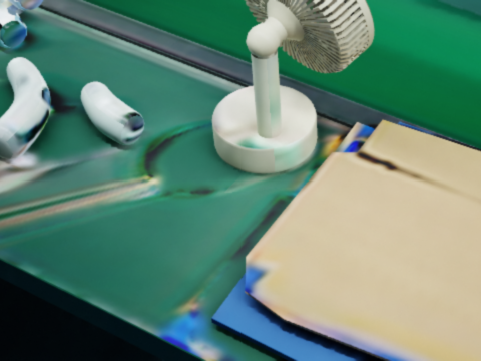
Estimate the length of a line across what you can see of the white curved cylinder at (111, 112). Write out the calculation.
Physical size ≈ 3.9 cm
Endpoints: (98, 129), (121, 101)
Size in the image = √((121 - 98)² + (129 - 101)²) = 36 px
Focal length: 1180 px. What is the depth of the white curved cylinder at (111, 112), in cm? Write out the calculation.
Depth = focal length × physical size / size in the image = 1180 × 3.9 / 36 = 127.8 cm
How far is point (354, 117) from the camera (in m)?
1.267
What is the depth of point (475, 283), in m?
1.049
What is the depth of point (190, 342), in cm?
104.9
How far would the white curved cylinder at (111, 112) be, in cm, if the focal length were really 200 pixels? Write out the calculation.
Depth = focal length × physical size / size in the image = 200 × 3.9 / 36 = 21.7 cm
